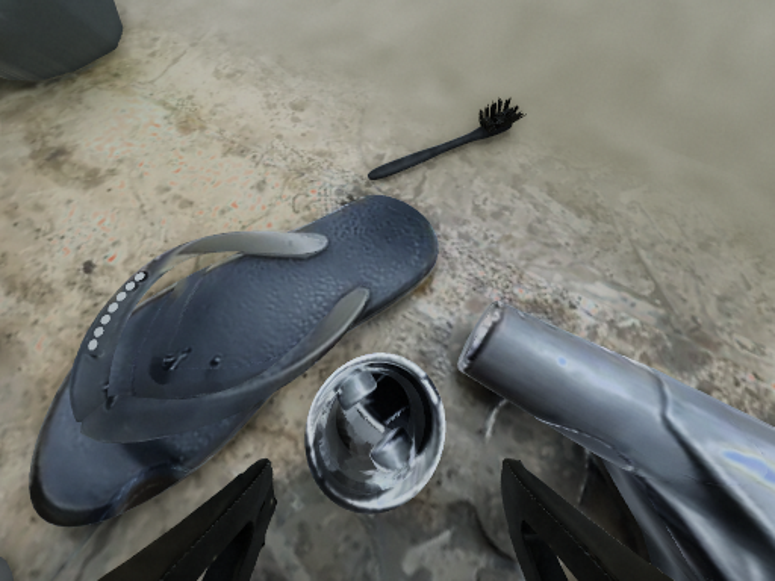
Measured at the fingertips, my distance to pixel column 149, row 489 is 14.9 centimeters.
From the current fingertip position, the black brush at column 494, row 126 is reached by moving 8.9 centimeters to the right, 16.1 centimeters up and 16.9 centimeters forward.
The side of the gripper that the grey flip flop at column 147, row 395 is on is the left.
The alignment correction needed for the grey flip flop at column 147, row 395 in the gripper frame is 14.4 centimeters to the left and 2.0 centimeters down.
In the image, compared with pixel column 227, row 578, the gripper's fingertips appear higher.
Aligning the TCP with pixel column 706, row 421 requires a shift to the right.
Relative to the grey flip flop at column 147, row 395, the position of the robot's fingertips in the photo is lower.
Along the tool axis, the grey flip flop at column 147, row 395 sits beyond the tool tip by 6.8 centimeters.
